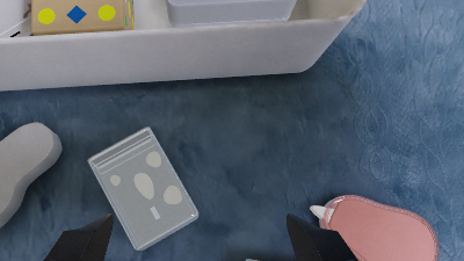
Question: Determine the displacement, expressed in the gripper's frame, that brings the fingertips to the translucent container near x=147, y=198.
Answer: 3.1 cm to the left, 1.6 cm down, 6.1 cm forward.

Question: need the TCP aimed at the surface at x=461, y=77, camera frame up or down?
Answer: Up.

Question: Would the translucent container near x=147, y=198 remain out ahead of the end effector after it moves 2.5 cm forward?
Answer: Yes.

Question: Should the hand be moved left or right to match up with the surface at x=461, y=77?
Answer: Right.

